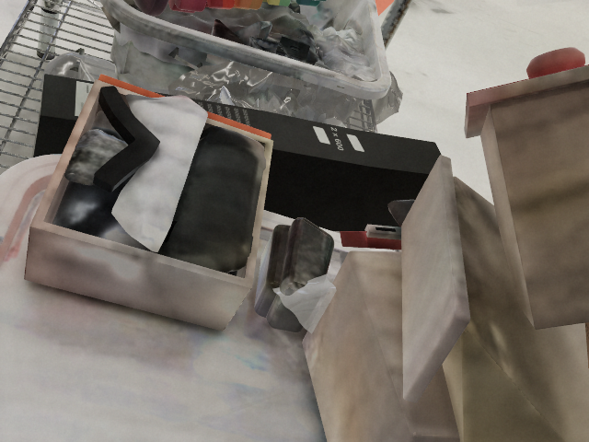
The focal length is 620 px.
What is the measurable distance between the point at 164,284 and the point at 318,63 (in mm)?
487

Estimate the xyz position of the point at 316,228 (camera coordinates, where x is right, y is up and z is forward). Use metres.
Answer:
(0.016, -0.006, 0.449)

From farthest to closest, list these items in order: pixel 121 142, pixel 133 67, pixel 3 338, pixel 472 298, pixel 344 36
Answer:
pixel 344 36 > pixel 133 67 > pixel 121 142 > pixel 3 338 > pixel 472 298

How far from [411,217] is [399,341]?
76 mm

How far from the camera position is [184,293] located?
0.390 meters

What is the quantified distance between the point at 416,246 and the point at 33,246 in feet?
0.723

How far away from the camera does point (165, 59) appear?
2.477ft

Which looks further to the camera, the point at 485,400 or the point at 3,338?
the point at 3,338

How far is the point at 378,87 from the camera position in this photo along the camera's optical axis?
768mm

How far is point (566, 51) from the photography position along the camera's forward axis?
291 mm

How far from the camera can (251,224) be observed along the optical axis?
16.01 inches

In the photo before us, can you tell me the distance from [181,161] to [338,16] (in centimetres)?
66.7

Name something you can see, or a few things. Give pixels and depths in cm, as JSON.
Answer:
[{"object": "open box", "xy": [120, 263], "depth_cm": 37.0}, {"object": "black bent strip", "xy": [107, 181], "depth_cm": 37.6}]

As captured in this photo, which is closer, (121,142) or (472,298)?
(472,298)

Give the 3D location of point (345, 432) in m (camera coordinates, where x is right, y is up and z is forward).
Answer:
(0.030, -0.125, 0.369)

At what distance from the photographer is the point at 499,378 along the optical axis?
285mm

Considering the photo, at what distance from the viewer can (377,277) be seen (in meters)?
0.378

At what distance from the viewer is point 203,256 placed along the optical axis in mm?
380
